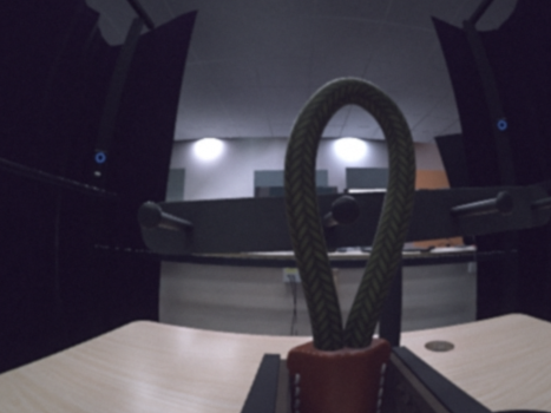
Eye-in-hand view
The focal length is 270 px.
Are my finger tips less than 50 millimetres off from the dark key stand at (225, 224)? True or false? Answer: false
